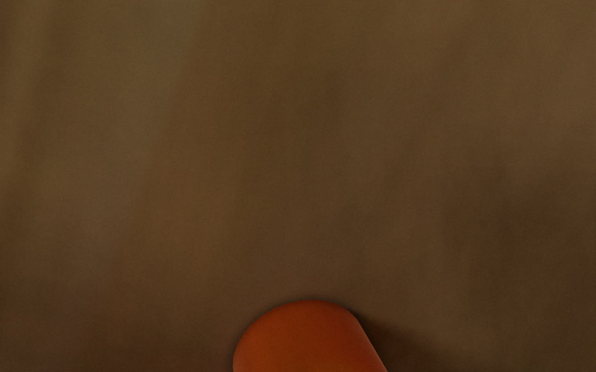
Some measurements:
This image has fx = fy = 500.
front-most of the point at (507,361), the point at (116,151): The point at (116,151).
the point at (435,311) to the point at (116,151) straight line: 0.085 m.
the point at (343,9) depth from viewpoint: 0.093 m.
